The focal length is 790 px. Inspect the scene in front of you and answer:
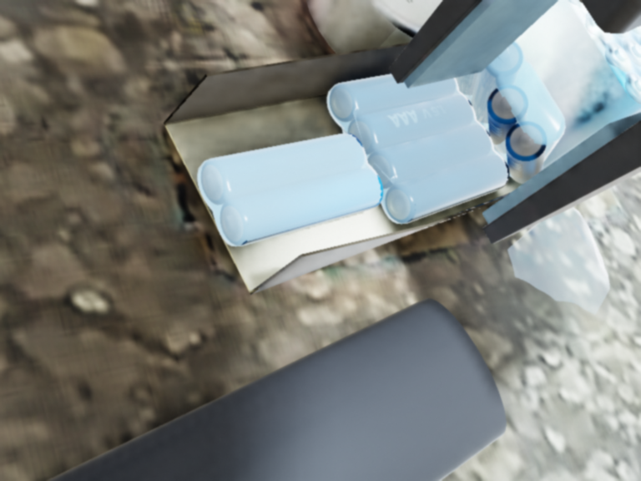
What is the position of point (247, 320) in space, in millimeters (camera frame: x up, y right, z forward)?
(-17, -16, 171)

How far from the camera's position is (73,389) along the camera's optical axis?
0.476 ft

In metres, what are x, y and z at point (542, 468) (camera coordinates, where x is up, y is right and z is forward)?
(-0.057, 0.056, 0.198)

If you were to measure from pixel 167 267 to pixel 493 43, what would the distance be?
0.09 m

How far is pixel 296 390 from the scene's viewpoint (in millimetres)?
162

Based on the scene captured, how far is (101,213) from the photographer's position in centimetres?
16.4

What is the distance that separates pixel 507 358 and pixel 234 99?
0.10 m

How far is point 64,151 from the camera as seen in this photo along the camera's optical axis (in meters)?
0.17

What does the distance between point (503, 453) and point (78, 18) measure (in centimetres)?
14.5

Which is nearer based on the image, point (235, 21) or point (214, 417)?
point (214, 417)

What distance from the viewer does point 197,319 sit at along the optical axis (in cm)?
16.5

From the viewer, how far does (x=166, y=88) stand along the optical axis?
0.616 ft

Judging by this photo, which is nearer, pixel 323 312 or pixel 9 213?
pixel 9 213

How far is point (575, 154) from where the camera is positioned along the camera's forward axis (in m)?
0.16

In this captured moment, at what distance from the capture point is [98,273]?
0.518ft

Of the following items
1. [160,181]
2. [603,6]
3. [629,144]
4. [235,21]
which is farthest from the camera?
[235,21]

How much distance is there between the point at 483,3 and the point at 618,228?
0.13 metres
